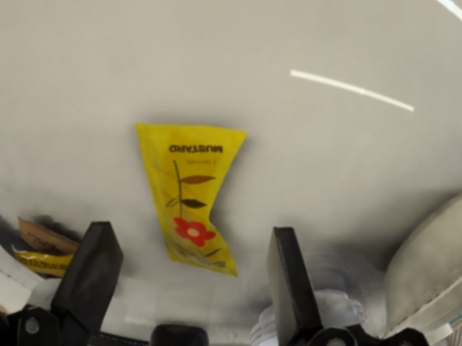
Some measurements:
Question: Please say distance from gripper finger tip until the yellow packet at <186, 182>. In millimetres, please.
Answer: 19

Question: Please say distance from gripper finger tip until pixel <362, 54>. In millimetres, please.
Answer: 90

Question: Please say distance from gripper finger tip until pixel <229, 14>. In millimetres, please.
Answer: 76

